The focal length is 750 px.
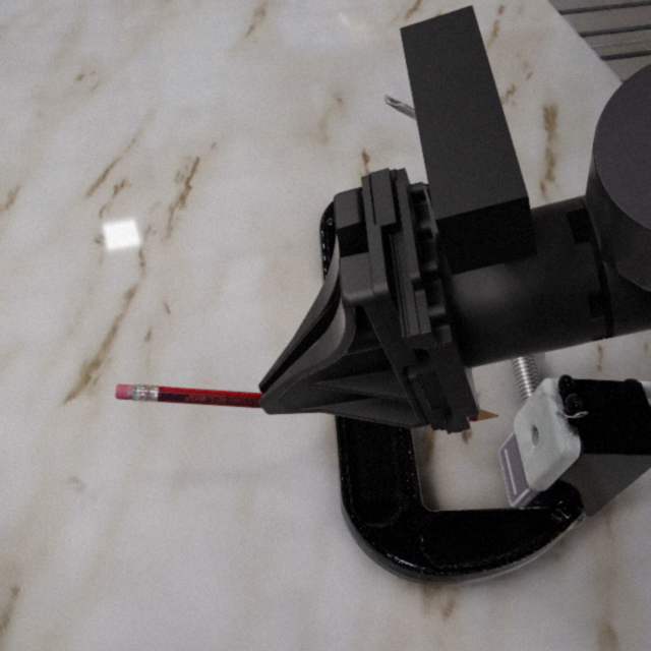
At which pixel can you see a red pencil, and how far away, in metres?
[205, 395], 0.356 metres

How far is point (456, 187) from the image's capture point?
0.206 meters

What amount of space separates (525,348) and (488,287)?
0.030 meters

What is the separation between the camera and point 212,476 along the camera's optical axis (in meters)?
0.429

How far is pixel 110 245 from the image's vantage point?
52.2cm

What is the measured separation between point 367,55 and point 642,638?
522 mm

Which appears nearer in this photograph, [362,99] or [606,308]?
[606,308]

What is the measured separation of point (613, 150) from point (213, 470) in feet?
0.978

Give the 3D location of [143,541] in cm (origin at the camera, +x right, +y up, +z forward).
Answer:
(-9.8, -11.7, 40.3)

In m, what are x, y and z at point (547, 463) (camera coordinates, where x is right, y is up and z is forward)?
(0.114, -0.071, 0.384)

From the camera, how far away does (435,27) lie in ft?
0.815

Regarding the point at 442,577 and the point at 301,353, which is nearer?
the point at 301,353

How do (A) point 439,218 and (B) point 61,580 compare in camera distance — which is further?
(B) point 61,580

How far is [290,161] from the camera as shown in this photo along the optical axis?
59.2cm

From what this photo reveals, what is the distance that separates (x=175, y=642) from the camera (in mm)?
375

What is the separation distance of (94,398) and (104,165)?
0.672ft

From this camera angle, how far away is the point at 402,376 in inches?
11.77

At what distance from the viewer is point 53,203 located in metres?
0.539
